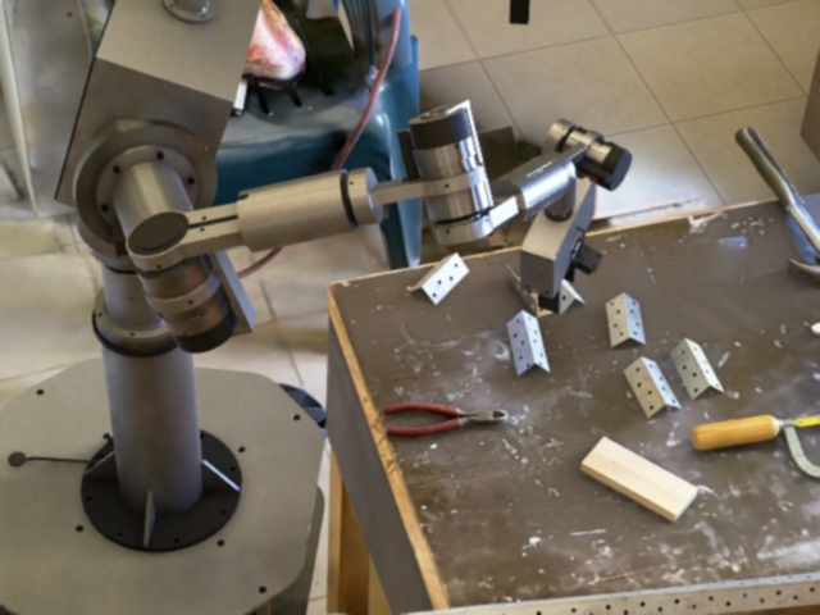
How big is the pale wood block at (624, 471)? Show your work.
Real size: about 13.6 cm
Edges: (590, 452), (687, 506)
Size in the image = sqrt((687 - 590)^2 + (506 - 452)^2) = 111 px
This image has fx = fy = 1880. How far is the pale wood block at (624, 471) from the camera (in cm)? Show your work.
Distance = focal length * real size / size in the image = 1880 * 13.6 / 111 = 230.3 cm
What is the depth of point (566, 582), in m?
2.183
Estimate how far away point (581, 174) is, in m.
2.151
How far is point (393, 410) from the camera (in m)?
2.349
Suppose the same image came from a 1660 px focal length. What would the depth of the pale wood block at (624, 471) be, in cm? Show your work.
Distance = focal length * real size / size in the image = 1660 * 13.6 / 111 = 203.4 cm
